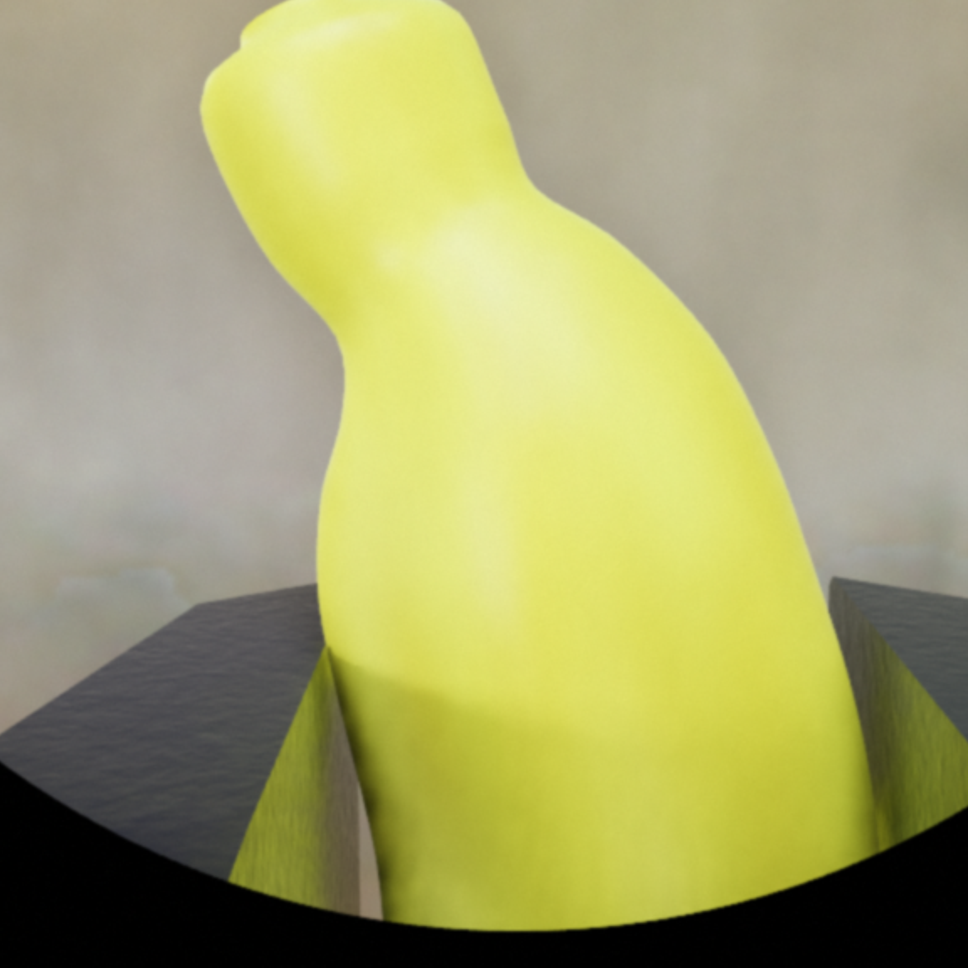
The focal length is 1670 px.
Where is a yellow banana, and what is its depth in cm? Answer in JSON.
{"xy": [590, 718], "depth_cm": 6.1}
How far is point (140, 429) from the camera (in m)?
0.13
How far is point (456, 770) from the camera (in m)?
0.06
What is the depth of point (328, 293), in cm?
6.9
